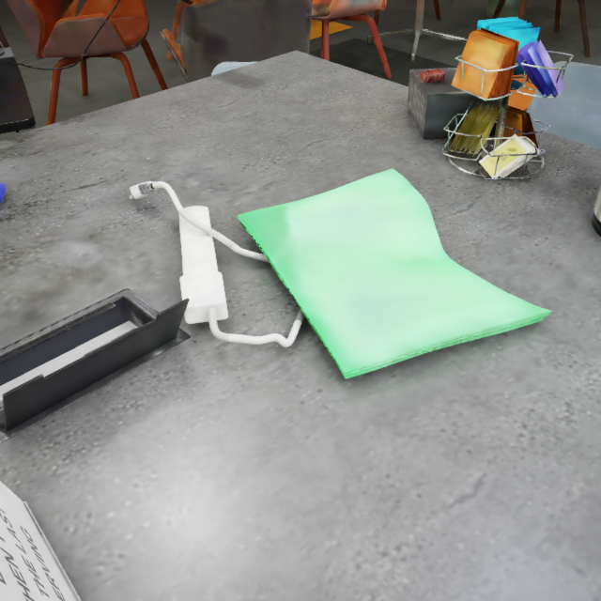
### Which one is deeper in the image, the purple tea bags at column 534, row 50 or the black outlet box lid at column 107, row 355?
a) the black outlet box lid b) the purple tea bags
b)

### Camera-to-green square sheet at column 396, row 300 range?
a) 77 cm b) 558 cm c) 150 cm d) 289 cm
a)

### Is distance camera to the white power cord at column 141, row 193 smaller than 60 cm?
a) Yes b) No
b)

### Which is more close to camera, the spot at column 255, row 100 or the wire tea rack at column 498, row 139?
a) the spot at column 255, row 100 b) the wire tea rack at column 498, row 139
b)

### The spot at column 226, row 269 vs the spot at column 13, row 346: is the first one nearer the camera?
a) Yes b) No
b)

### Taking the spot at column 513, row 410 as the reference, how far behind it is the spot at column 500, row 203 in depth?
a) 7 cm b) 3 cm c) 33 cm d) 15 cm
c)

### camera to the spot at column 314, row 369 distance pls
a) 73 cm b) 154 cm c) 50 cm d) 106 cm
a)

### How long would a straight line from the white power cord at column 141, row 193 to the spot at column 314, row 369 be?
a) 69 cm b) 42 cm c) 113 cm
b)

